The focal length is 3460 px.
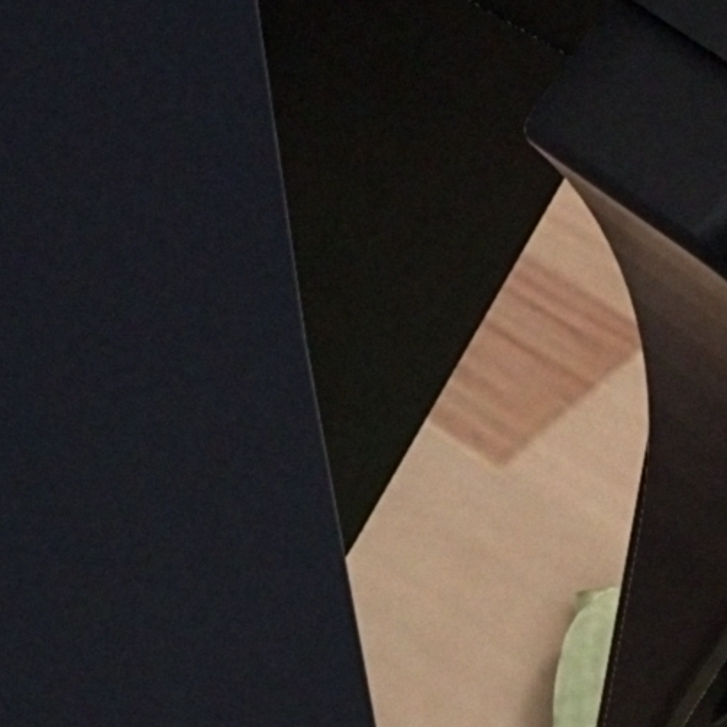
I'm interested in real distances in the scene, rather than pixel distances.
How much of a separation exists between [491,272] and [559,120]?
4.58 inches

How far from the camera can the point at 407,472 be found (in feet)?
1.466

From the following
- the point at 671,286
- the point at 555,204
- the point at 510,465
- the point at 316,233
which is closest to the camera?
the point at 671,286

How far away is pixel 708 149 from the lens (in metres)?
0.236

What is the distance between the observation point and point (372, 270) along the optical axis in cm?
34.3

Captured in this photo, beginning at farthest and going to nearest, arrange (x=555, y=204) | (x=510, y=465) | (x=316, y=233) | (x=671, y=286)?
1. (x=555, y=204)
2. (x=510, y=465)
3. (x=316, y=233)
4. (x=671, y=286)

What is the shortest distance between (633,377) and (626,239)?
0.661ft

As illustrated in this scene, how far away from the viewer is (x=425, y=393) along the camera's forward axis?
0.360 metres

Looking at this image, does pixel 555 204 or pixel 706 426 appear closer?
pixel 706 426

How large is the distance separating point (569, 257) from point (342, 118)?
0.480 ft

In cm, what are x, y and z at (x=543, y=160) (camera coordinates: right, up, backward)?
(1.8, 2.1, -35.5)

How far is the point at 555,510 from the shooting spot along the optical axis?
1.444 feet

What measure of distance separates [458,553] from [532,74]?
4.10 inches

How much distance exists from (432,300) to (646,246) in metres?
0.103

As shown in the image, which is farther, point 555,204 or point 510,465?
point 555,204

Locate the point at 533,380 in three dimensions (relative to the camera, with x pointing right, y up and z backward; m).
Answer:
(0.022, -0.002, -0.456)

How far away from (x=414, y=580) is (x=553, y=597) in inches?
0.70

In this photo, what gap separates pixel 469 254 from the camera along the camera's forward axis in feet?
1.162

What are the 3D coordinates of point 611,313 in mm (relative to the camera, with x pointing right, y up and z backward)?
(33, 7, -463)

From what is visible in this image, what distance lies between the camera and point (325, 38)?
1.052 ft

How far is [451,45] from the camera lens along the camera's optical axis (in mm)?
335

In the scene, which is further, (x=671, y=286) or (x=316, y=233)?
(x=316, y=233)

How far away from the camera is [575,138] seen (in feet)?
0.792
